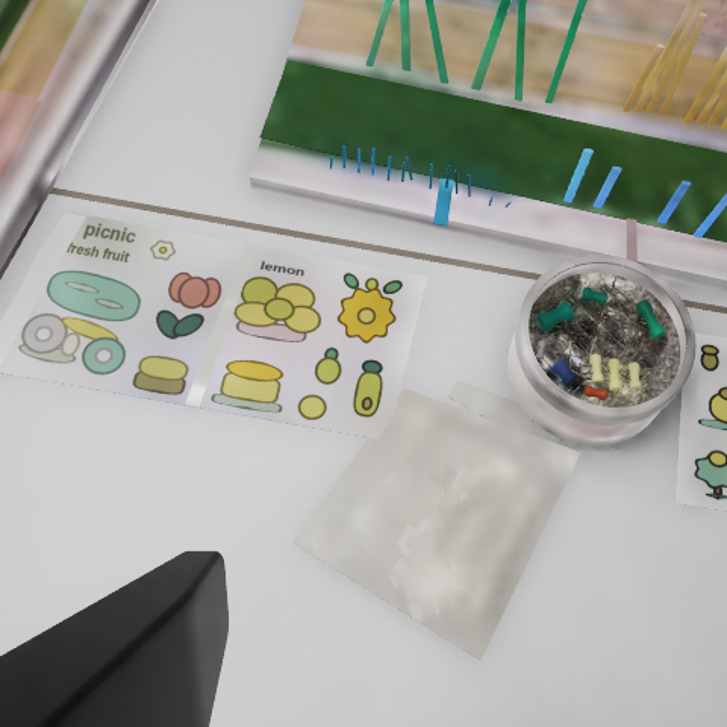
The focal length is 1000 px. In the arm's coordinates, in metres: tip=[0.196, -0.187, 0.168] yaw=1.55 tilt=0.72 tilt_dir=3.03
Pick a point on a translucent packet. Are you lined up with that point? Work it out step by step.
Translucent packet: at (488, 482)
Where the gripper would land, going straight down: (443, 724)
Offset right in the image ~ 0.015 m
Offset up in the image ~ 0.077 m
Image right, in the arm's axes = (cos(yaw), sin(yaw)) = (cos(1.55), sin(1.55)) = (0.021, 1.000)
Image up, in the arm's axes = (-sin(yaw), cos(yaw)) = (-1.000, 0.021)
Move = offset right * image right + offset up * image up = 0.015 * (0.021, 1.000) + 0.077 * (-1.000, 0.021) = (-0.077, 0.017) m
Goal = tip + move = (0.196, -0.187) + (-0.077, 0.017) = (0.119, -0.170) m
Distance to move = sqrt((-0.077)**2 + 0.017**2) = 0.079 m
Lined up (within 0.02 m)? 0.079 >= 0.02, so no
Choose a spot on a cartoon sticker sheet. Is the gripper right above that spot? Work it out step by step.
Cartoon sticker sheet: at (185, 338)
Where the gripper would land, going straight down: (443, 724)
Offset right in the image ~ -0.094 m
Offset up in the image ~ 0.130 m
Image right, in the arm's axes = (cos(yaw), sin(yaw)) = (cos(1.55), sin(1.55)) = (0.021, 1.000)
Image up, in the arm's axes = (-sin(yaw), cos(yaw)) = (-1.000, 0.021)
Move = offset right * image right + offset up * image up = -0.094 * (0.021, 1.000) + 0.130 * (-1.000, 0.021) = (-0.132, -0.091) m
Goal = tip + move = (0.196, -0.187) + (-0.132, -0.091) = (0.064, -0.278) m
Distance to move = sqrt((-0.132)**2 + (-0.091)**2) = 0.160 m
Lined up (within 0.02 m)? 0.160 >= 0.02, so no
